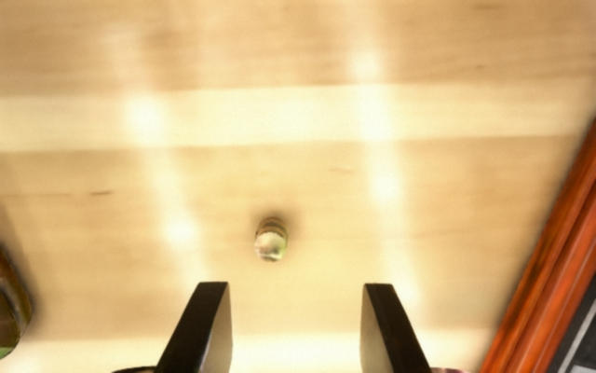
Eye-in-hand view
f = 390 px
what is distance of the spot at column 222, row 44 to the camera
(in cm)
17.8 centimeters

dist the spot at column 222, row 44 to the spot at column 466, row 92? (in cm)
11.5 centimeters

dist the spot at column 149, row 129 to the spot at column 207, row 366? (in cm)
14.2 centimeters

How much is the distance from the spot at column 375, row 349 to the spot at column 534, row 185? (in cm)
15.6 centimeters

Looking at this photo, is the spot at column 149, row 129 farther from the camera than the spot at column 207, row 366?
yes

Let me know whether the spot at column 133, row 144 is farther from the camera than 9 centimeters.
yes

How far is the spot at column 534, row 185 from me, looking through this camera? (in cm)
19.3 centimeters

